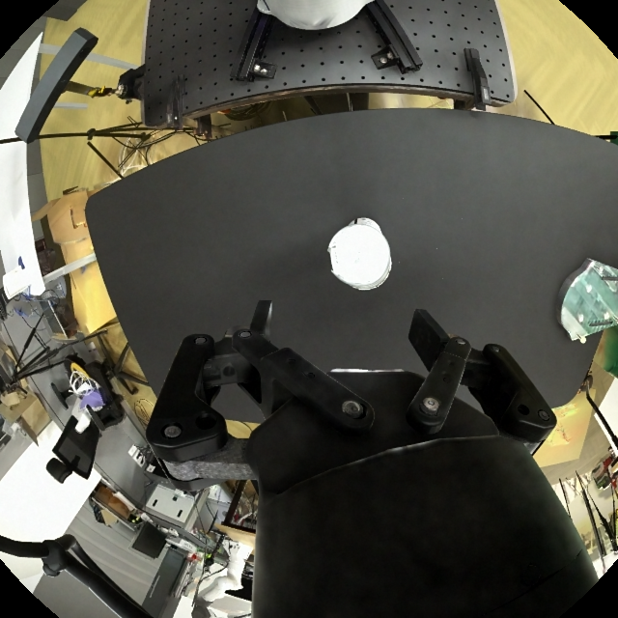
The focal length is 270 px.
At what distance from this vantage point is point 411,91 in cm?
31.1

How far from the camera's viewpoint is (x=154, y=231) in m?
0.500

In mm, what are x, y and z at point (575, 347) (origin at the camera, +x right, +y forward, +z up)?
(638, 431, -91)

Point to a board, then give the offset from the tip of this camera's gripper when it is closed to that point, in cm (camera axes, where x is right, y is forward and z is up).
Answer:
[596, 305], offset (60.5, 18.8, 0.8)

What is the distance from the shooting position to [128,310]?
61.6 cm

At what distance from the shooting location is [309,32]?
272 millimetres

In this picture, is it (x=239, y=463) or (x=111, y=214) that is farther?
(x=111, y=214)

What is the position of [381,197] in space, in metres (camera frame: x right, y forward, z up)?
(0.116, 0.401, 0.178)

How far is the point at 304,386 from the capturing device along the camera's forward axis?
0.080 m

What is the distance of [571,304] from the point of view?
377 millimetres

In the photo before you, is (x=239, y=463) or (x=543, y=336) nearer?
(x=239, y=463)

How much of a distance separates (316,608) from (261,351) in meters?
0.086

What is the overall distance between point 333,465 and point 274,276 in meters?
0.454

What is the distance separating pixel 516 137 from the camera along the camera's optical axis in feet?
0.981

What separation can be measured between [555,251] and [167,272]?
0.799 metres

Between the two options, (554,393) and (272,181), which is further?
(554,393)

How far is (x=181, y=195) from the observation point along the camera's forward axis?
17.94 inches

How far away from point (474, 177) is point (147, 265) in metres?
0.672
